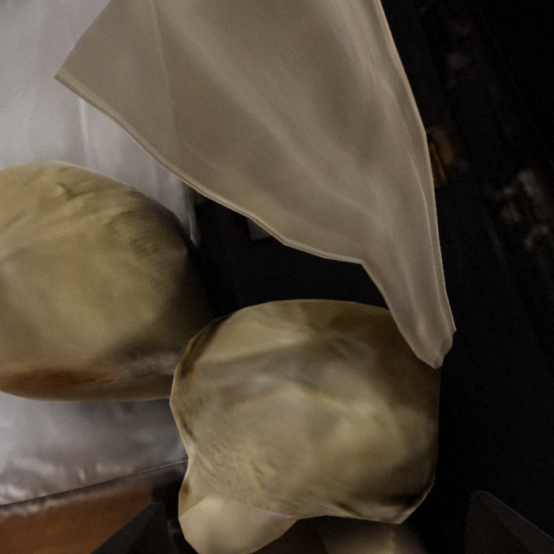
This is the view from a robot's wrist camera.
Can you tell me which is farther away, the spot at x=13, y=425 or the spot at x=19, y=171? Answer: The spot at x=13, y=425
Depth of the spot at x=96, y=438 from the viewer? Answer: 0.168 m
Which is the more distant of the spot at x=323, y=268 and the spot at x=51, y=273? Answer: The spot at x=323, y=268
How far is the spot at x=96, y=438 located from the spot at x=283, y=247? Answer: 0.085 m
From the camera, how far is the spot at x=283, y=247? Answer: 0.169 m
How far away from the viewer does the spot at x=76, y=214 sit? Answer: 0.139 m
